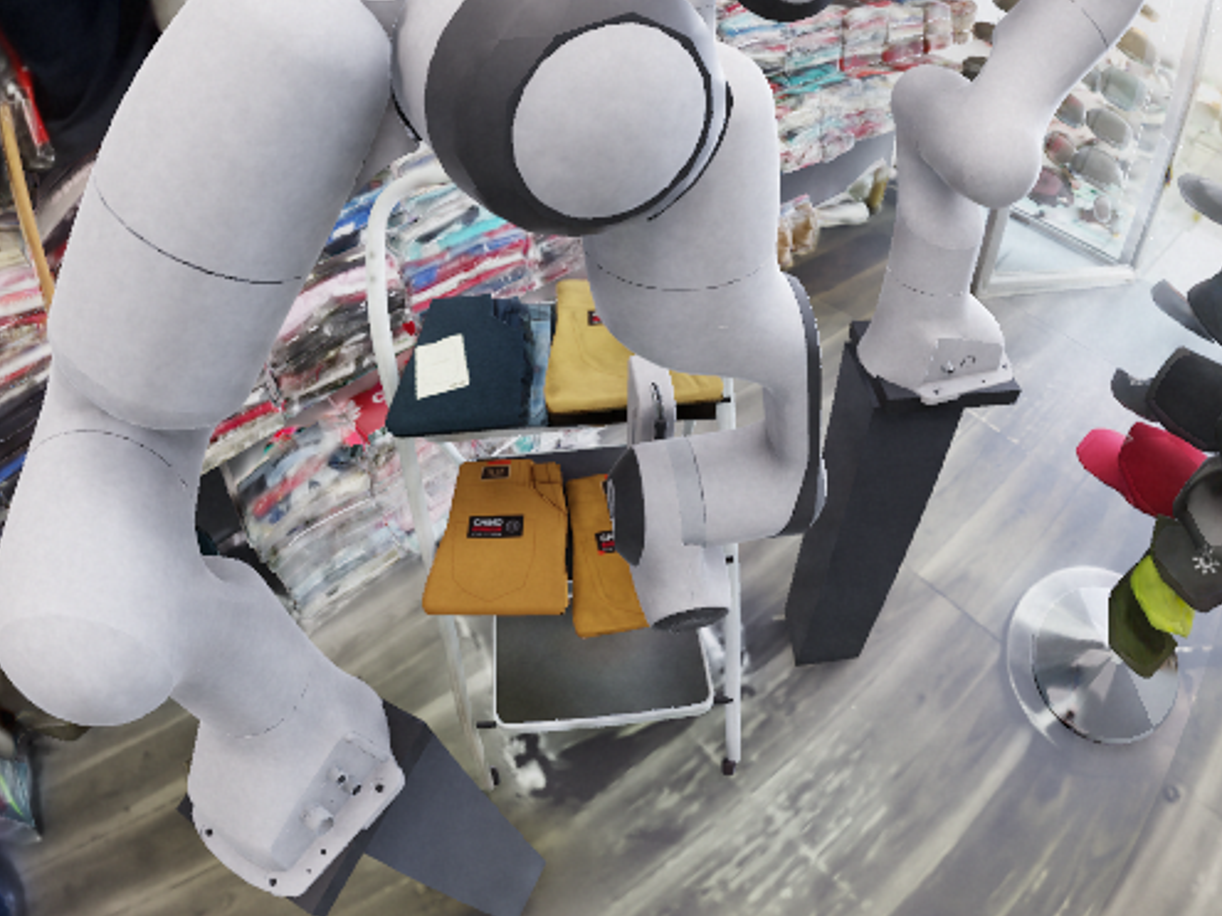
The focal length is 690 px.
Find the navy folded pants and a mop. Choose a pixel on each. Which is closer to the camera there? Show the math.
Navy folded pants: pixel (480, 366), depth: about 85.8 cm
Mop: pixel (43, 272), depth: about 66.6 cm
Comparison: 66.6 < 85.8
Answer: mop
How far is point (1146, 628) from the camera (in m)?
0.89
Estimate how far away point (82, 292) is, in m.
0.20
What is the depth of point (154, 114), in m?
0.18
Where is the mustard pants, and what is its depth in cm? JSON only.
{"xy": [517, 554], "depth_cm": 93.6}
